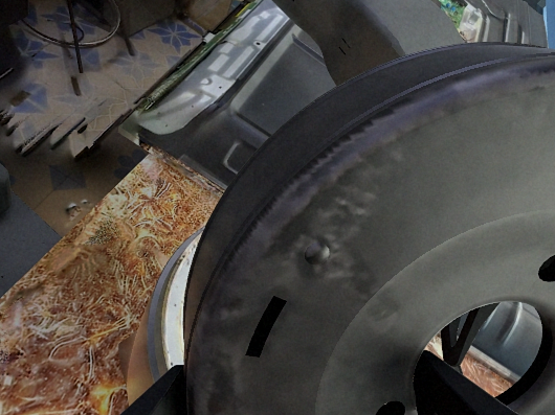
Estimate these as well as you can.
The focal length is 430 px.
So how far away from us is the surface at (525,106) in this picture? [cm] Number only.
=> 7.4
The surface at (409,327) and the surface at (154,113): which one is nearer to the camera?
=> surface at (409,327)
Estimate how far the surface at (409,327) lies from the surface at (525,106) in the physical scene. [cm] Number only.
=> 5.2
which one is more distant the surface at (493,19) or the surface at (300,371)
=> surface at (493,19)
